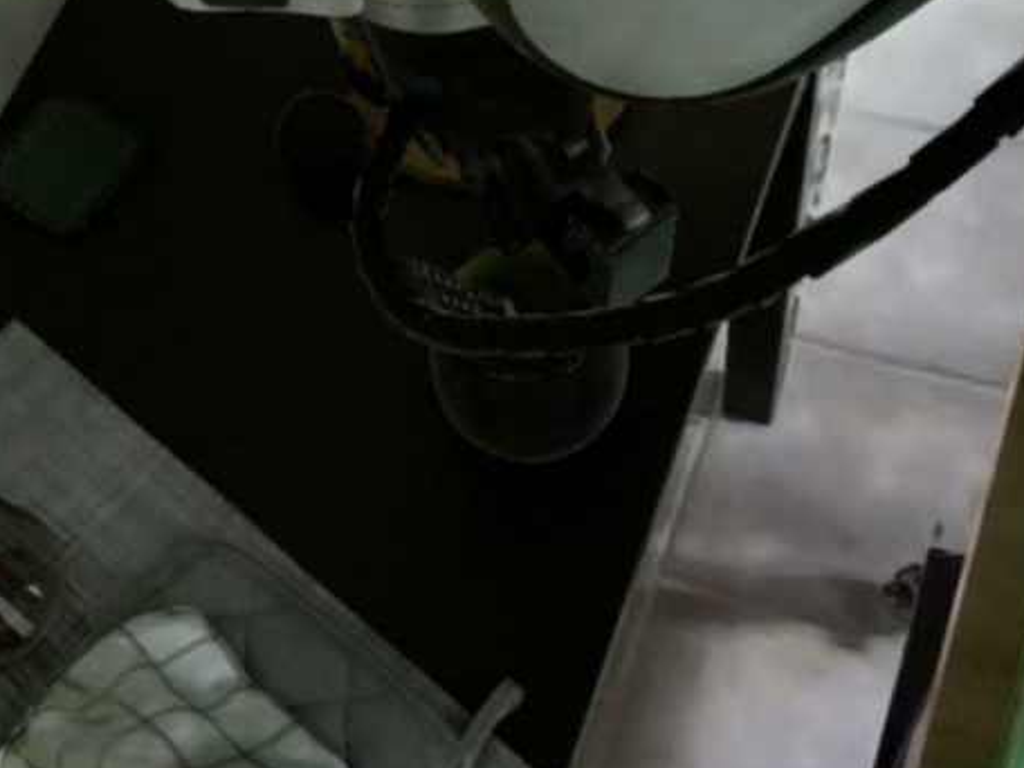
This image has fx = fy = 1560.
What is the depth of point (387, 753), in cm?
79.0
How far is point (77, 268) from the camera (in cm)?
98.1
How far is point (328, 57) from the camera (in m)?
1.03
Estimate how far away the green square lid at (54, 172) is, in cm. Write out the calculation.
Physical size ~ 9.3 cm
Edges: (20, 212), (110, 110)
Size in the image = sqrt((110 - 20)**2 + (212 - 110)**2) = 136 px
Distance from the camera = focal length * physical size / size in the image = 1560 * 9.3 / 136 = 106.7 cm
